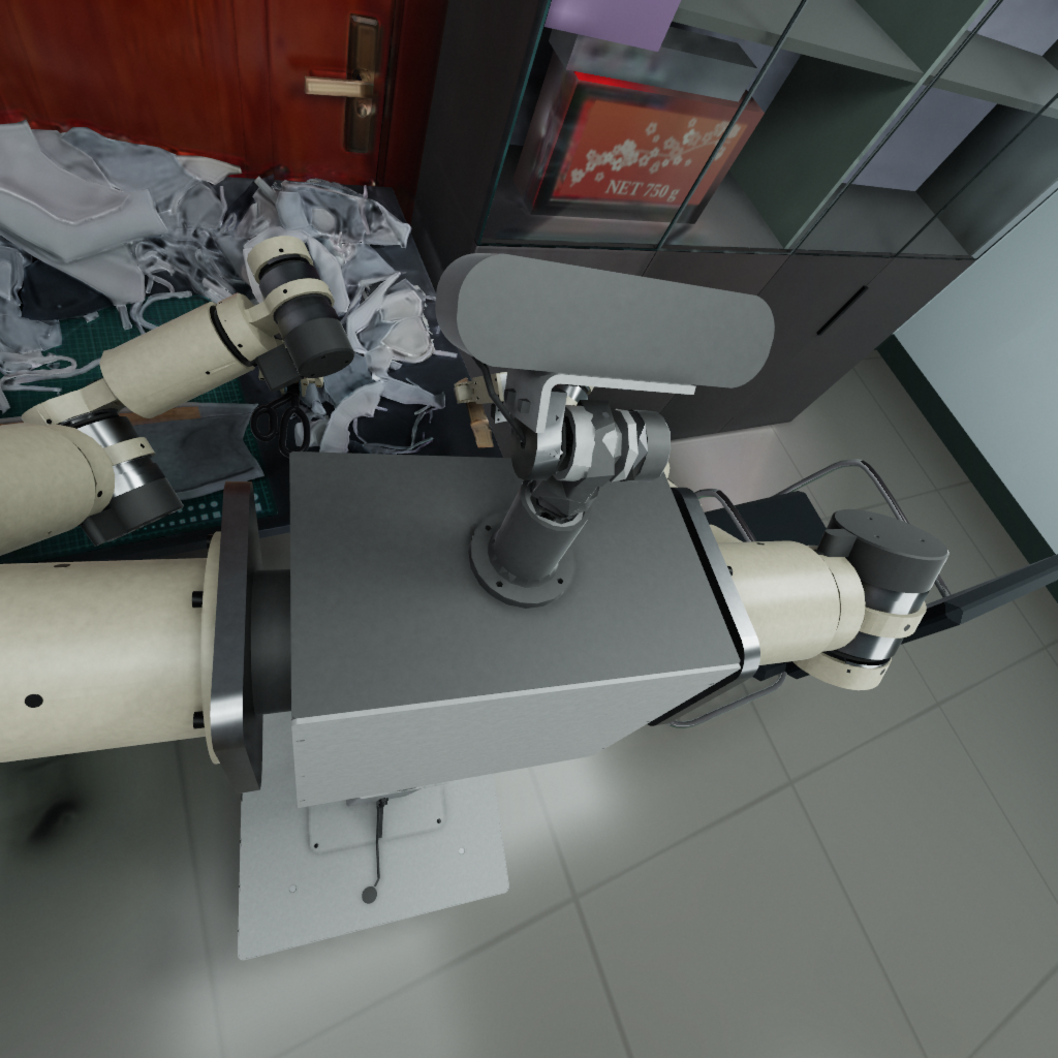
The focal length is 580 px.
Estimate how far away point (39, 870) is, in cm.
118.8
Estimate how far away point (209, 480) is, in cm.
87.2
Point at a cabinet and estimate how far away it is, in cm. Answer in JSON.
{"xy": [804, 141], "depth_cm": 120.3}
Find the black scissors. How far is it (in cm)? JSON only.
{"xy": [293, 406], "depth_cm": 84.8}
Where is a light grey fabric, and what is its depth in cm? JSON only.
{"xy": [94, 219], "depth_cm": 93.9}
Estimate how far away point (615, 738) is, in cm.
53.8
